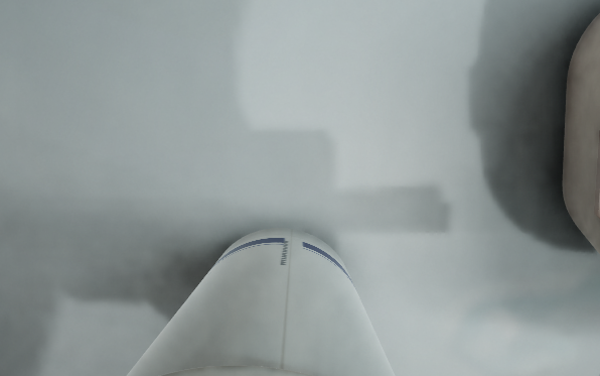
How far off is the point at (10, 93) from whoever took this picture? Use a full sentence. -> The range from the camera to the point at (10, 93) is 13.3 cm.
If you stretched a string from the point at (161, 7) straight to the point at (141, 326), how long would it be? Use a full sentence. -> The real-world distance between the point at (161, 7) and the point at (141, 326) is approximately 11.4 cm.
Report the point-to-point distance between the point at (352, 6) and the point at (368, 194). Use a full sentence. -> The Euclidean distance from the point at (352, 6) to the point at (368, 194) measures 6.0 cm.
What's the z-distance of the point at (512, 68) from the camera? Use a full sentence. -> The point at (512, 68) is at a depth of 12.9 cm.
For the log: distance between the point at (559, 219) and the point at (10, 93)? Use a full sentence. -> The real-world distance between the point at (559, 219) and the point at (10, 93) is approximately 18.9 cm.
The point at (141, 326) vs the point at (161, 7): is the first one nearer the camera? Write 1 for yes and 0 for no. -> 0
